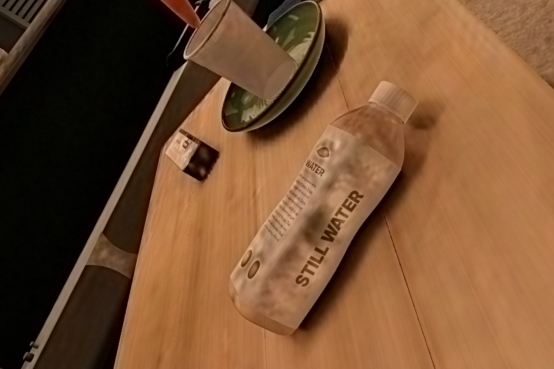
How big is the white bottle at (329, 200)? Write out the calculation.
Actual span ~ 18.9 cm
Edges: (250, 321), (389, 111)
Span in pixels = sqrt((389 - 250)**2 + (321 - 111)**2) = 252 px
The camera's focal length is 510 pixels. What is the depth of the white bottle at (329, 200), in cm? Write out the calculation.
Depth = focal length * actual span / span in pixels = 510 * 18.9 / 252 = 38.2 cm
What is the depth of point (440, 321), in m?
0.305
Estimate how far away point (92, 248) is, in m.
1.122
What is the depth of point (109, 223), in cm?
114.4
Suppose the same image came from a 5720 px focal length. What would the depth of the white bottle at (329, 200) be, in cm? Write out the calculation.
Depth = focal length * actual span / span in pixels = 5720 * 18.9 / 252 = 429.0 cm
